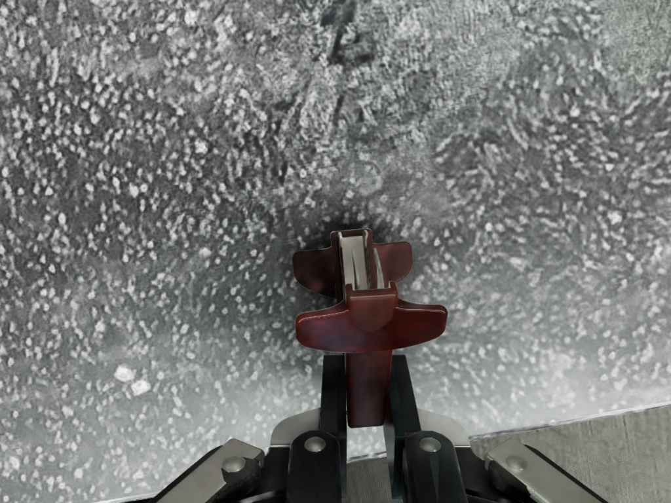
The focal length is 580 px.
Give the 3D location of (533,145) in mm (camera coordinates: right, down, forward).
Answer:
(66, -36, 194)

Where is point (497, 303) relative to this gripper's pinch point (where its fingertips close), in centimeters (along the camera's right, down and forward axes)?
(4.6, -2.4, 1.4)

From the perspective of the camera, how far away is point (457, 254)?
19.6 centimetres

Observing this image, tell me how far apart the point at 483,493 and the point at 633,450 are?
1.131 meters

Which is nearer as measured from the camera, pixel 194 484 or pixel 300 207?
pixel 194 484

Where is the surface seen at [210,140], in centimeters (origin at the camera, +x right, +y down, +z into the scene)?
(-4.2, -3.7, 19.4)

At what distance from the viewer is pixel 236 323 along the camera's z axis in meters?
0.198

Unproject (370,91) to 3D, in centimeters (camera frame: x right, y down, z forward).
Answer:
(1.2, -5.3, 19.3)

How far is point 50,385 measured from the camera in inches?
7.84

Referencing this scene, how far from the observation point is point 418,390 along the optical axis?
0.653 feet

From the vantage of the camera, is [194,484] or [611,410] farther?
[611,410]

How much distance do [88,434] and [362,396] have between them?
103 millimetres

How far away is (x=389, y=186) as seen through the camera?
195mm

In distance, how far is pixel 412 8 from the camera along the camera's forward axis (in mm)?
191

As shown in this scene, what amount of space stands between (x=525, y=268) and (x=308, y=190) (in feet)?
0.256

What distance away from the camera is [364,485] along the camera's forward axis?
1.089 meters

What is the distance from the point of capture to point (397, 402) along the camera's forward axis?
0.157m

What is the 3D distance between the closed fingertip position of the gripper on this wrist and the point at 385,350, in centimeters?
3.5

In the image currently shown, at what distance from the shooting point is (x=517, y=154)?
0.637 ft

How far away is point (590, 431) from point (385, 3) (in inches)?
42.69

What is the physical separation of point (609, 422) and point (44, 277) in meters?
1.117

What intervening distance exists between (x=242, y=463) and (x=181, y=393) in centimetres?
7.5

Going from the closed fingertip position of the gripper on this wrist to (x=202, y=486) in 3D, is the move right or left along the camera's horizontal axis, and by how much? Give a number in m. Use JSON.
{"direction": "left", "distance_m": 0.038}
